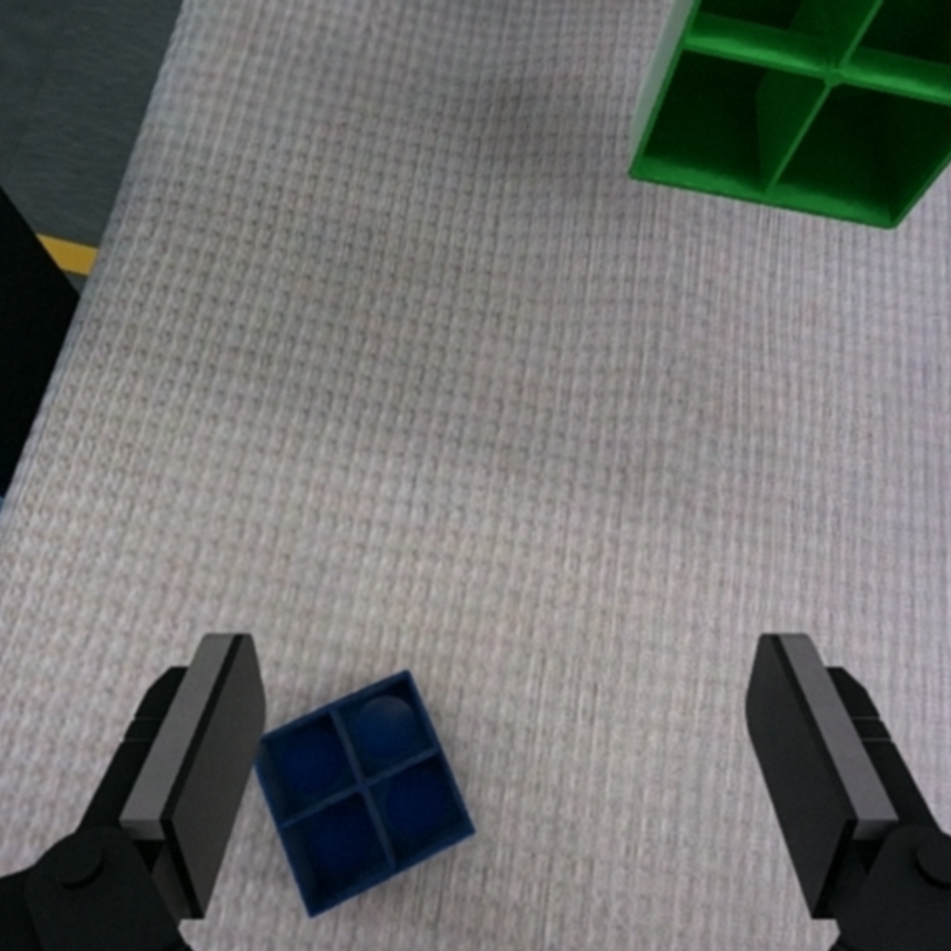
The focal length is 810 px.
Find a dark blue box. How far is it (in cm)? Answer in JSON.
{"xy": [356, 817], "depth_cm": 32.0}
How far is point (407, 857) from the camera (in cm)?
29.9
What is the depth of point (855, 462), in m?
0.416
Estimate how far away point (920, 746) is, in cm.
37.7
